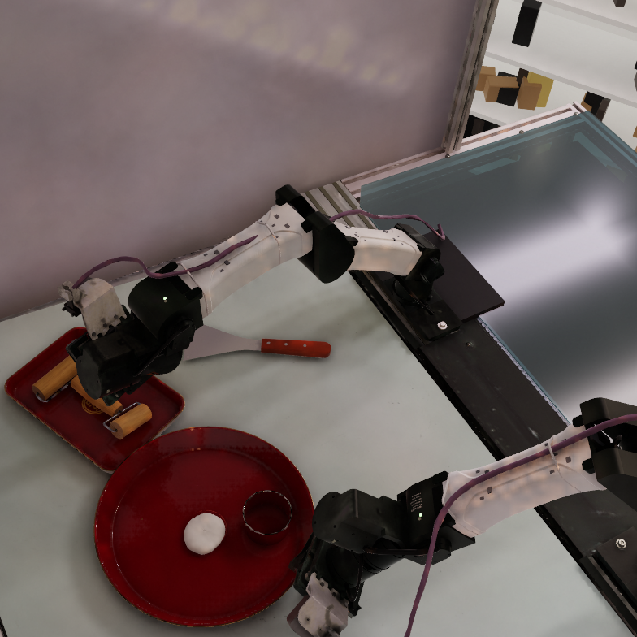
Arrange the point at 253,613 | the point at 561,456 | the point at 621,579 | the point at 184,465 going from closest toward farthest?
1. the point at 561,456
2. the point at 253,613
3. the point at 621,579
4. the point at 184,465

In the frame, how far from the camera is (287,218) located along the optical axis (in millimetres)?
1199

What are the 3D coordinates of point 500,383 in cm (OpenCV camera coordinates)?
(29.0, 10.3, 150.1)

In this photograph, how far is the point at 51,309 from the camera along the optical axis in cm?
153.9

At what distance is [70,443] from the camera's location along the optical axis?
1.353 meters

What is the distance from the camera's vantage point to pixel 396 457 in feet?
4.615

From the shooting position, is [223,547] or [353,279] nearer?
[223,547]

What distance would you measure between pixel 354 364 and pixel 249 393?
0.178 m

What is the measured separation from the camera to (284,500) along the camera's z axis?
1311mm

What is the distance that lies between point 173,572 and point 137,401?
0.285 meters

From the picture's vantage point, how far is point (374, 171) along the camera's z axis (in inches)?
71.24

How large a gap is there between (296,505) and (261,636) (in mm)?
192

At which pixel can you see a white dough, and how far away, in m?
(201, 540), 1.282 m

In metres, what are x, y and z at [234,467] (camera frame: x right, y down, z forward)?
(-0.123, 0.218, 1.372)

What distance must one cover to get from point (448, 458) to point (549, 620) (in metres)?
0.270

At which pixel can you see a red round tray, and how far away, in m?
[188,459], 1.375 m

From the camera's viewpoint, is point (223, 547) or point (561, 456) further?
point (223, 547)

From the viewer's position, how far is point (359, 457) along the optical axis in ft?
4.603

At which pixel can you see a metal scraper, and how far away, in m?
[218, 340], 1.513 m

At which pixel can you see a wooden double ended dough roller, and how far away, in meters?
(132,418), 1.371 meters

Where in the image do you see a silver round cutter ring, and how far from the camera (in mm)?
[283, 504], 1319 mm

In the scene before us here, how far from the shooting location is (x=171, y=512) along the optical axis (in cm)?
131.9
